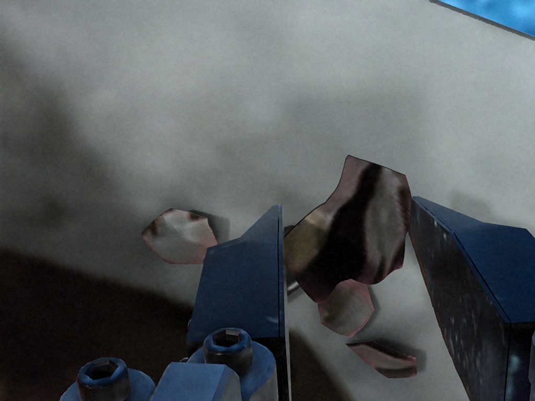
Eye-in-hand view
left/right shift for the small grey scrap at pixel column 188, row 229:
left: 4.2 cm
remaining stroke from the fingertips to the small grey scrap at pixel column 188, row 229:
6.2 cm
